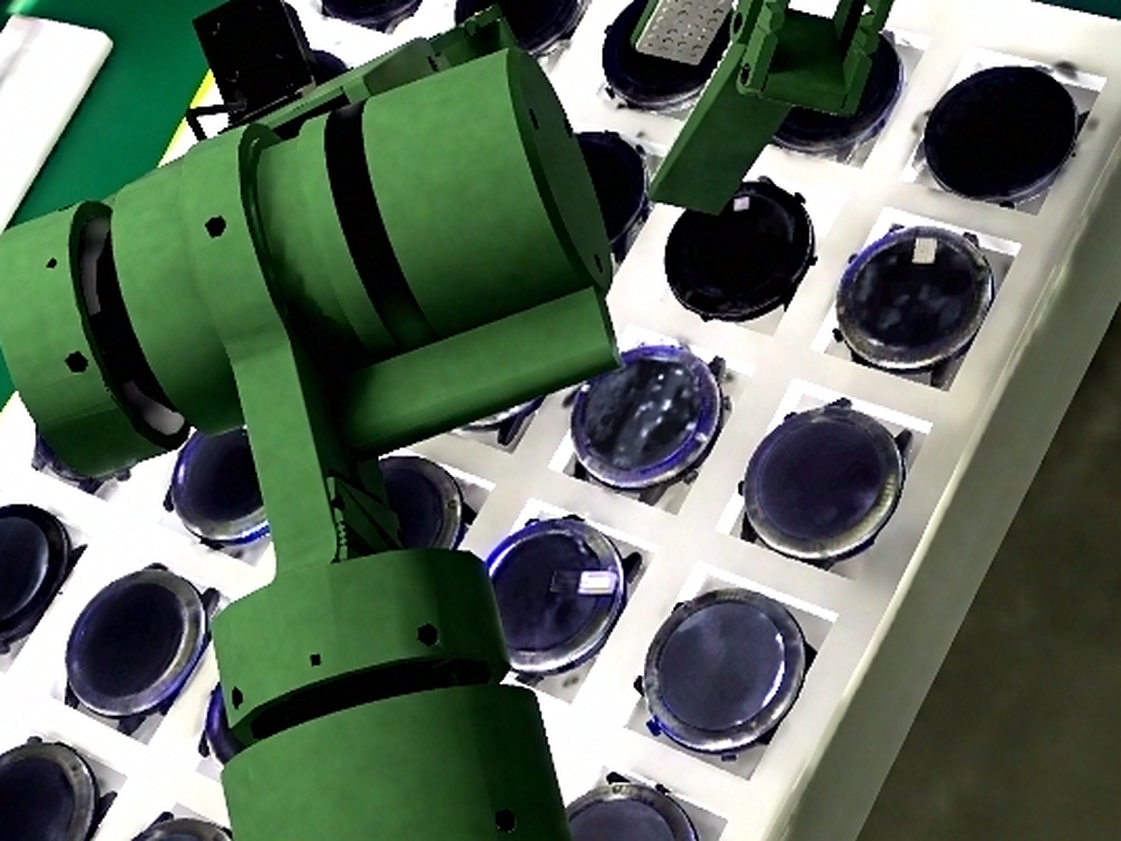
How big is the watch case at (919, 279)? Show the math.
Physical span ≈ 5.0 cm
Endpoints: (891, 374), (936, 227)
Span in pixels = √((936 - 891)² + (374 - 227)²) = 154 px
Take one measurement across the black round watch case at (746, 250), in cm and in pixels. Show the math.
Physical span ≈ 5.1 cm
Endpoints: (665, 274), (815, 231)
Span in pixels = √((815 - 665)² + (274 - 231)²) = 156 px
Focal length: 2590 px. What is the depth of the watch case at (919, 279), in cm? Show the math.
Depth = focal length · physical span / span in pixels = 2590 · 5.0 / 154 = 84.1 cm
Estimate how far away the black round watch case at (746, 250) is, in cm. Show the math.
Depth = focal length · physical span / span in pixels = 2590 · 5.1 / 156 = 84.7 cm
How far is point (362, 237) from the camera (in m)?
0.507
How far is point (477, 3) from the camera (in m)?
0.933
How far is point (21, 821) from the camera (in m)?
0.817
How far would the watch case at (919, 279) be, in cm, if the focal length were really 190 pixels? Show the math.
Depth = focal length · physical span / span in pixels = 190 · 5.0 / 154 = 6.2 cm
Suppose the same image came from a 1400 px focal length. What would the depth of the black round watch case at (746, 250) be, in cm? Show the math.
Depth = focal length · physical span / span in pixels = 1400 · 5.1 / 156 = 45.8 cm
